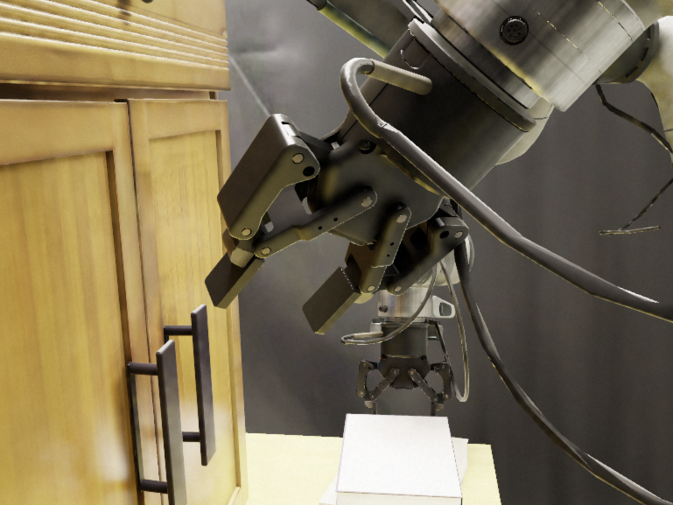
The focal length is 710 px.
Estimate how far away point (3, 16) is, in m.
0.37
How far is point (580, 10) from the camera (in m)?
0.28
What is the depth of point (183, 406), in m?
0.67
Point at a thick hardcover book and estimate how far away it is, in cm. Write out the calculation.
Pixel: (372, 461)
Edges: (339, 463), (457, 469)
Size in pixels = √((457 − 339)² + (469 − 463)²) = 118 px
Actual size ≈ 15.9 cm
Depth = focal length × actual size ÷ size in pixels = 710 × 15.9 ÷ 118 = 95.7 cm
